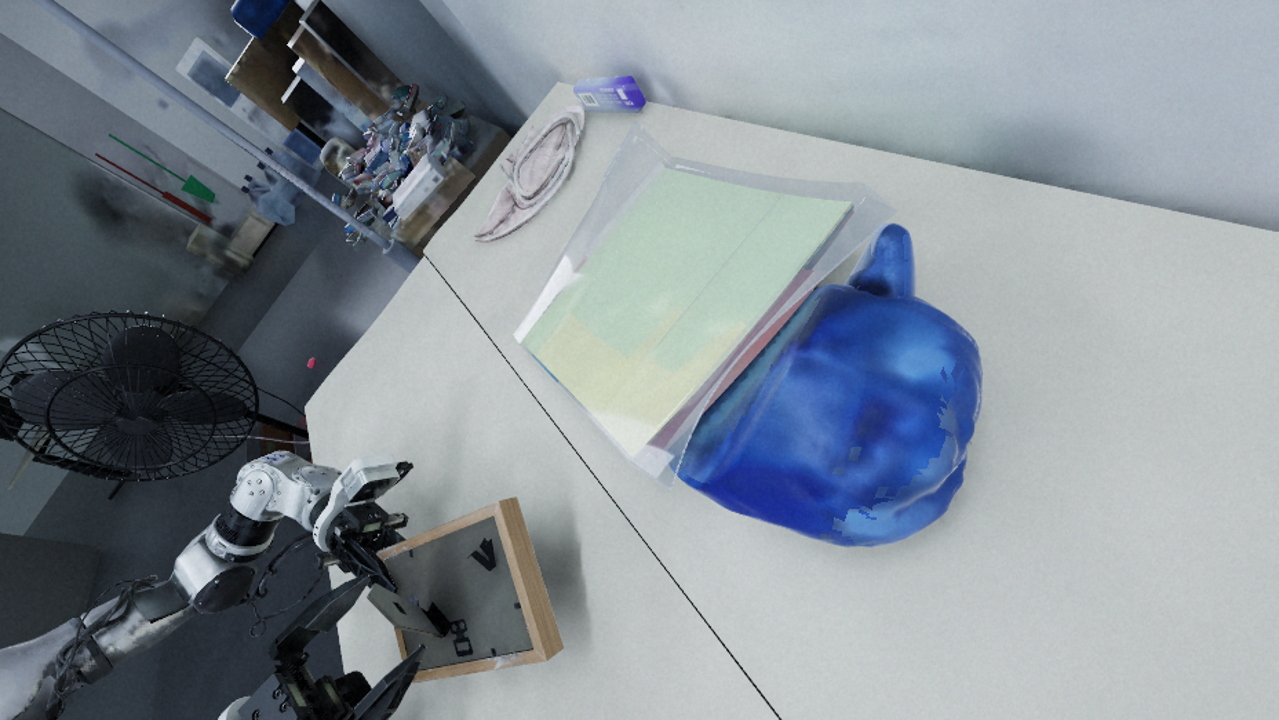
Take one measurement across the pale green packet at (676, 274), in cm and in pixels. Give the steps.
True size ≈ 28.0 cm
Edge pixels: (573, 402), (759, 173)
Size in the image = sqrt((759 - 573)^2 + (402 - 173)^2) = 295 px
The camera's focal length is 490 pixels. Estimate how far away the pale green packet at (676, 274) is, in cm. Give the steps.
Depth = focal length * true size / size in the image = 490 * 28.0 / 295 = 46.5 cm
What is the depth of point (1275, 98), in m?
0.238
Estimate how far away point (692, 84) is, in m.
0.603
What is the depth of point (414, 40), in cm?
157.2
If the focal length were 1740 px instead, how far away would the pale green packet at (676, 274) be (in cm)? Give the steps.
Depth = focal length * true size / size in the image = 1740 * 28.0 / 295 = 165.2 cm
